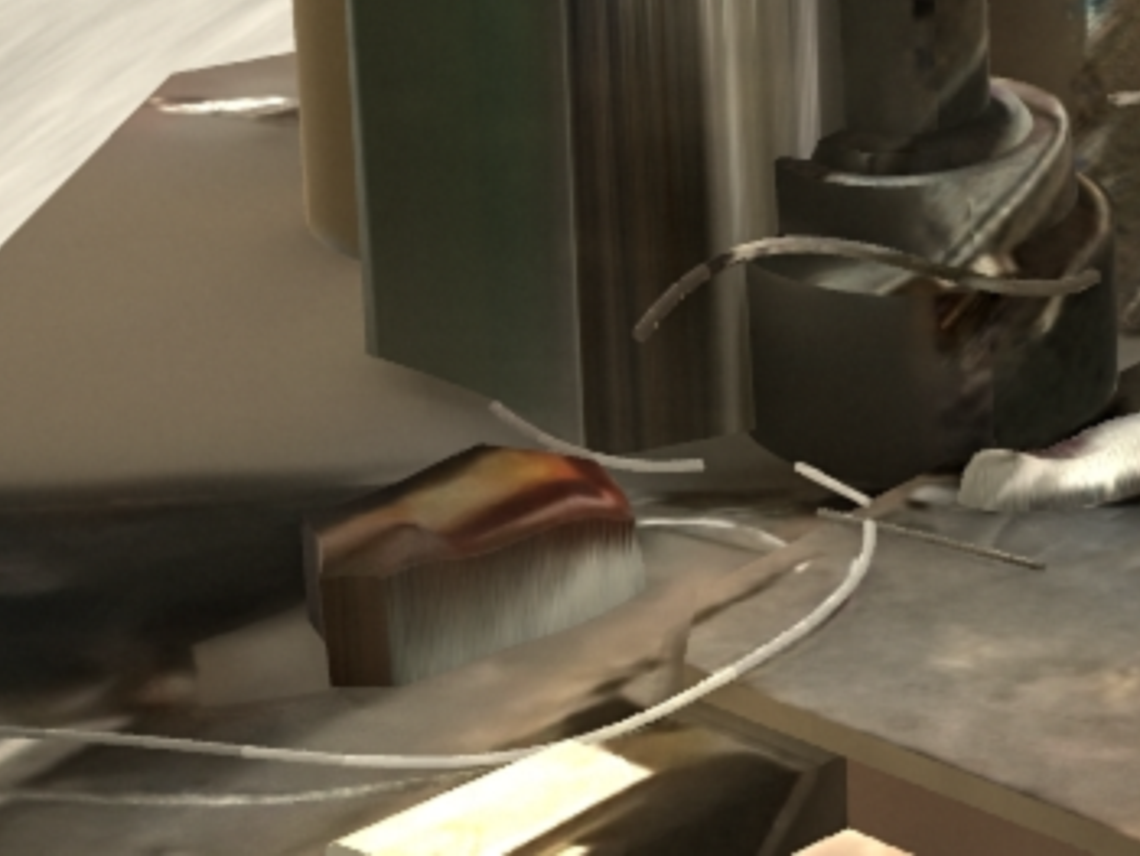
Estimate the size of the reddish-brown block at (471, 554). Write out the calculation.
Actual size: about 12.7 cm
Endpoints: (306, 614), (628, 498)
Size in the image = sqrt((628 - 306)^2 + (614 - 498)^2) = 342 px
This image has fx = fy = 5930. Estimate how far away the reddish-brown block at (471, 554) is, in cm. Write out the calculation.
Distance = focal length * actual size / size in the image = 5930 * 12.7 / 342 = 220.2 cm
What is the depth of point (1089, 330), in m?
2.275
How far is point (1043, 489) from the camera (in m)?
2.213
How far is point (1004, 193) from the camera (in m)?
2.250
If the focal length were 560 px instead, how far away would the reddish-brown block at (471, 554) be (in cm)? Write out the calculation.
Distance = focal length * actual size / size in the image = 560 * 12.7 / 342 = 20.8 cm
